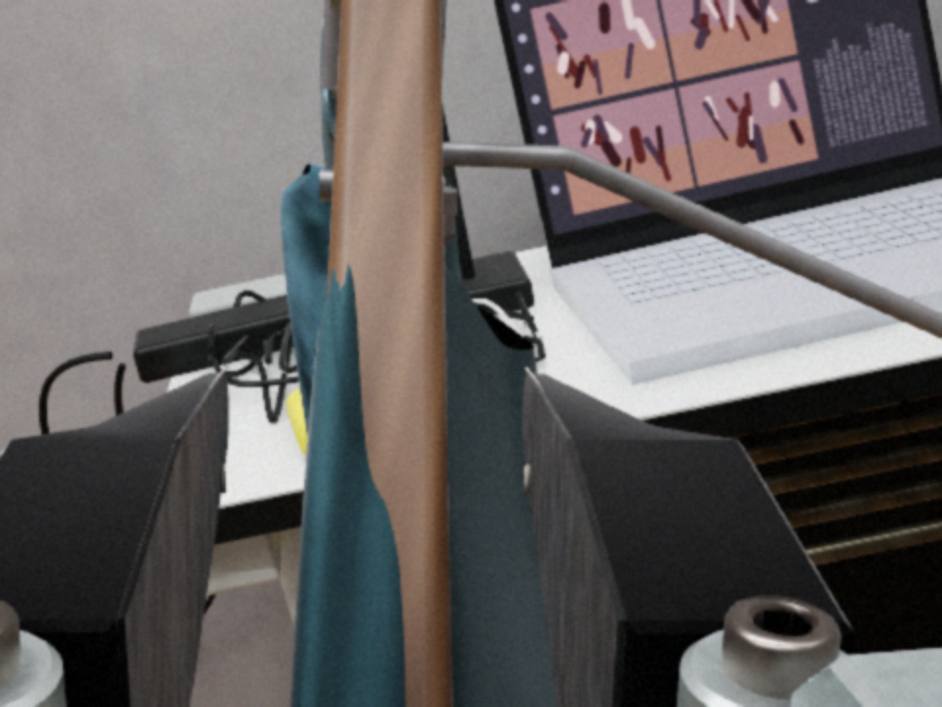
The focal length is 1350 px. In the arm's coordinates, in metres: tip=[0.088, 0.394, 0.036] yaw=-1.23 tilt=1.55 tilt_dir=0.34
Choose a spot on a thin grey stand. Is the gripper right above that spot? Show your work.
Thin grey stand: at (893, 307)
Where the gripper would land: (418, 621)
Gap right in the picture ≈ 0.091 m
Gap up in the picture ≈ 0.118 m
Picture right, in the arm's axes = (cos(yaw), sin(yaw)) = (cos(-1.23), sin(-1.23)) = (0.334, -0.942)
Picture up, in the arm's axes = (-sin(yaw), cos(yaw)) = (0.942, 0.334)
Move = gap right * picture right + gap up * picture up = 0.091 * (0.334, -0.942) + 0.118 * (0.942, 0.334) = (0.142, -0.046) m
Goal = tip + move = (0.088, 0.394) + (0.142, -0.046) = (0.230, 0.348) m
Length of the move = sqrt(0.142^2 + (-0.046)^2) = 0.149 m
Lined up (within 0.02 m)? 0.149 >= 0.02, so no
